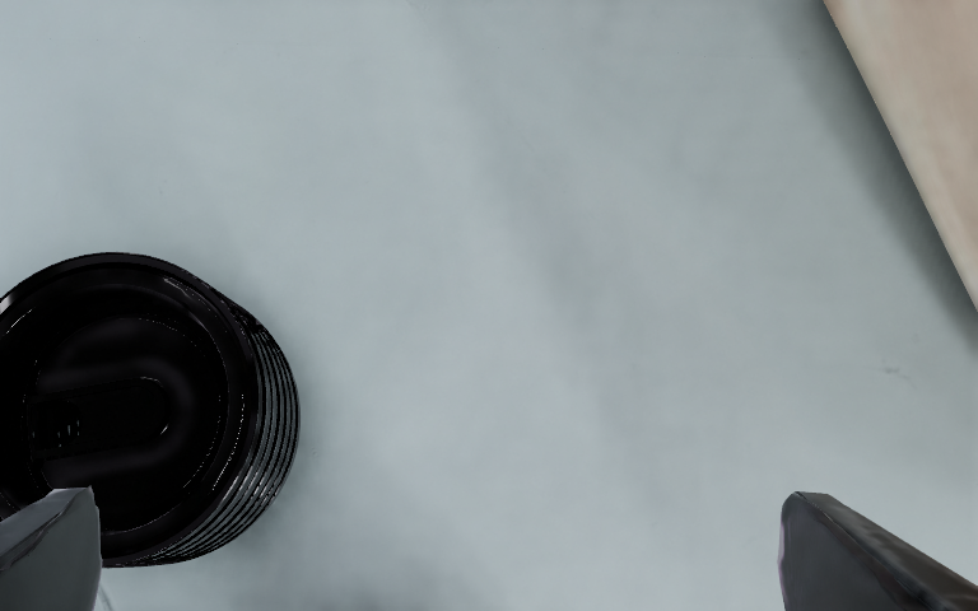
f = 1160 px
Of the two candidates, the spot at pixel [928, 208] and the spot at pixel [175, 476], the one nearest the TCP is the spot at pixel [175, 476].
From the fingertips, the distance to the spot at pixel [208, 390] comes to 220 millimetres.
